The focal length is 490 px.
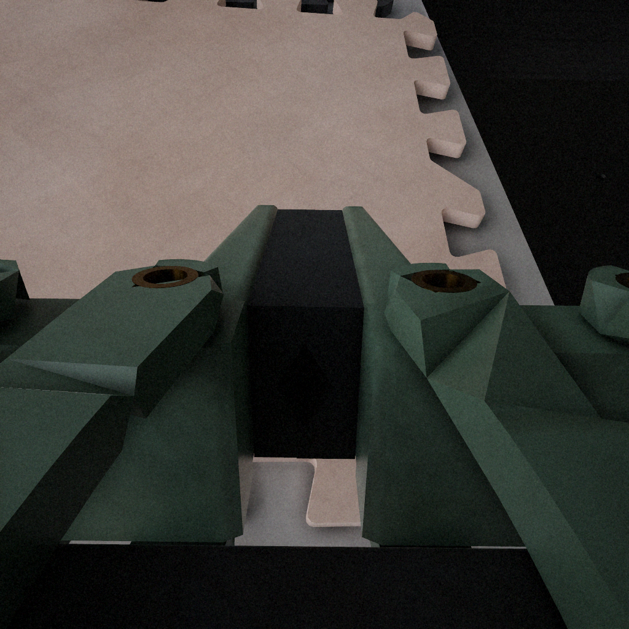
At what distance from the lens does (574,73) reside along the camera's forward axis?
1.300m

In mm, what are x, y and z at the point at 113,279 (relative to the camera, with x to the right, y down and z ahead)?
(-18, -3, 45)

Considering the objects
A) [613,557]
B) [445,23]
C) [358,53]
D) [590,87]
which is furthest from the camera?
[445,23]

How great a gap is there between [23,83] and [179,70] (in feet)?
0.245

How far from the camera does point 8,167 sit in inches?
8.32

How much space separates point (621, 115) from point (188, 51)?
0.534 metres

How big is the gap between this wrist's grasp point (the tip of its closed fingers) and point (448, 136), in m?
0.176

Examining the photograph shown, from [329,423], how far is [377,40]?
0.282 metres

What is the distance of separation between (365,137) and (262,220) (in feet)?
0.562

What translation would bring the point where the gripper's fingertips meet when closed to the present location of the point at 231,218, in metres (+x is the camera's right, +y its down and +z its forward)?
(-0.034, -0.030, 0.105)

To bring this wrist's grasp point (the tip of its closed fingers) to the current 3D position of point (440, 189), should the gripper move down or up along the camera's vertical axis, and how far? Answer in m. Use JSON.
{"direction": "up", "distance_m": 0.047}

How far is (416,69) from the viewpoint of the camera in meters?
0.272

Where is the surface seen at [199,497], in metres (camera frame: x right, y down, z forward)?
(-0.012, 0.019, 0.050)

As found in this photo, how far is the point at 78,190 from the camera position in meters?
0.208

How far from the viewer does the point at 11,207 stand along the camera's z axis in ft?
0.657

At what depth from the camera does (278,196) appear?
21.6 centimetres

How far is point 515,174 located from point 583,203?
0.072 meters

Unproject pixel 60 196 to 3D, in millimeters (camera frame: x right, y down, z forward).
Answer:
(-106, -49, 206)

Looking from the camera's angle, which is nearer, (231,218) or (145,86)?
(231,218)

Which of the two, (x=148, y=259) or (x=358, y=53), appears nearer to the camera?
(x=148, y=259)

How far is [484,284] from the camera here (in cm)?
4.6

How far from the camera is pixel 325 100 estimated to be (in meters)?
0.252

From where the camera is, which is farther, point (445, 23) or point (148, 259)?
point (445, 23)

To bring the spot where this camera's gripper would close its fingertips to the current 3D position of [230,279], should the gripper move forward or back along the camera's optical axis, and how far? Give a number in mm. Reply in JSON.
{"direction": "back", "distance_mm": 43}

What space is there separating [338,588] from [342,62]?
289 millimetres

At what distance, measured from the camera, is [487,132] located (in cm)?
53.6

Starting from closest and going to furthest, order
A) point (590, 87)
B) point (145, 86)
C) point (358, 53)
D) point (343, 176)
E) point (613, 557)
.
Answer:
point (613, 557)
point (343, 176)
point (145, 86)
point (358, 53)
point (590, 87)
